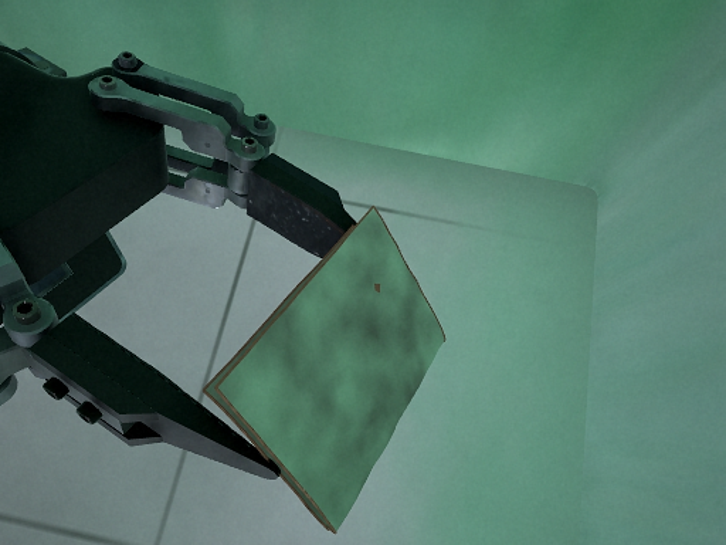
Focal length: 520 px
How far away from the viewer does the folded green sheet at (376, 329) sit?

Around 14.1 cm.

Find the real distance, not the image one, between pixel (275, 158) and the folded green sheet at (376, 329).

Around 6.7 cm.

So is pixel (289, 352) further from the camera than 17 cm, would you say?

Nope.

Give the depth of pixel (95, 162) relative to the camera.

Around 14.6 cm.

